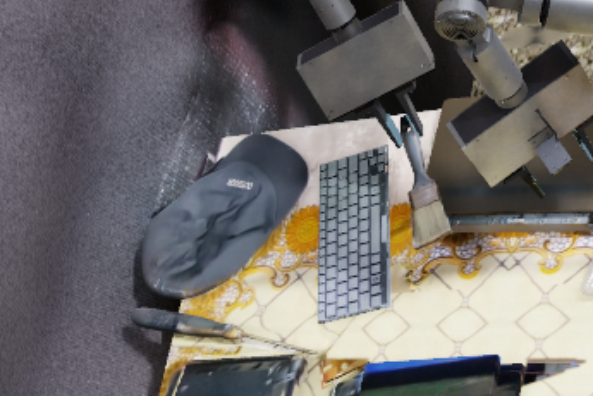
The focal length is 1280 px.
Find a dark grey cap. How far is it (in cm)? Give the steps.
Position in the image: (229, 204)
Edge pixels: (147, 290), (299, 153)
Span in pixels = sqrt((299 - 147)^2 + (290 - 153)^2) = 205 px
Physical span: about 29.9 cm
Depth = focal length * physical span / span in pixels = 1280 * 29.9 / 205 = 186.7 cm
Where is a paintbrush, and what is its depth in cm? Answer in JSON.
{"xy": [434, 216], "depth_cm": 160.5}
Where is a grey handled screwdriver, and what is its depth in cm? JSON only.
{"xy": [207, 329], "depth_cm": 180.8}
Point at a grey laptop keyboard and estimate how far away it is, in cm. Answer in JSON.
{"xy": [360, 233], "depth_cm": 176.8}
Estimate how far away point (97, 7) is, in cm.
182.3
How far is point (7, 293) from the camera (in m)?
1.70
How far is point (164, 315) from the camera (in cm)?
185.0
